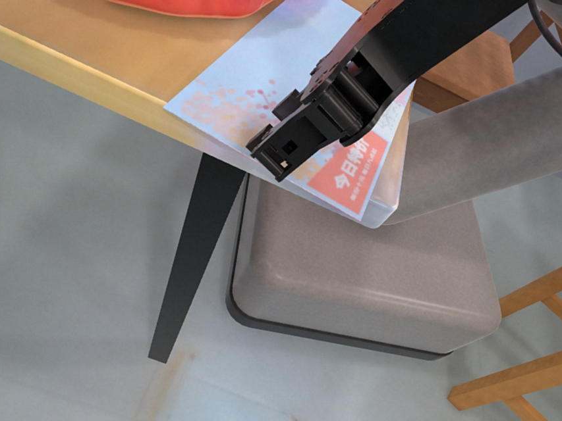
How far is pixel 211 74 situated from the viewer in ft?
0.860

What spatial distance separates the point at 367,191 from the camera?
0.821 ft

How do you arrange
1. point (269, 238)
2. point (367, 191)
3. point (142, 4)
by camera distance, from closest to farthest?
1. point (367, 191)
2. point (142, 4)
3. point (269, 238)

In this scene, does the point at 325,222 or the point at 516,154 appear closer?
the point at 516,154

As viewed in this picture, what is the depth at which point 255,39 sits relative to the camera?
29.9 cm

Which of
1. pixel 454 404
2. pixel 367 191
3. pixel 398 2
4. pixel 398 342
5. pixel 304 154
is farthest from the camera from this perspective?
pixel 454 404

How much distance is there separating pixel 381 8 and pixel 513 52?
4.444 feet

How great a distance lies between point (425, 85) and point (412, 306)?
0.577 m

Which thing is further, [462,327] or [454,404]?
[454,404]

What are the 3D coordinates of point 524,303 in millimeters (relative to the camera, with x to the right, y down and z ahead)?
(695, 266, 1160)

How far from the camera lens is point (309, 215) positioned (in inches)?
32.98

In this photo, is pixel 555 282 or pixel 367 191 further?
pixel 555 282

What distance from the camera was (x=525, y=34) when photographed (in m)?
1.214

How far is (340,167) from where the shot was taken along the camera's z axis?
0.254 m

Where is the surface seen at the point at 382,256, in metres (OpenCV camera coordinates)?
(0.209, 0.094, 0.841)

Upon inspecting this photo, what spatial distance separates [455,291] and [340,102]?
2.663ft

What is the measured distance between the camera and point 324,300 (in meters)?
0.772

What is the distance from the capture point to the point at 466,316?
83.0 centimetres

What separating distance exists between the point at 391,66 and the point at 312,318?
2.448ft

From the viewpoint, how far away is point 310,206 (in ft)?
2.795

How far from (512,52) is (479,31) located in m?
1.374

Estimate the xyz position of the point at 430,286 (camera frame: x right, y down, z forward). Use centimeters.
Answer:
(30.8, 15.6, 83.8)

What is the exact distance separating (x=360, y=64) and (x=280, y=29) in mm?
170
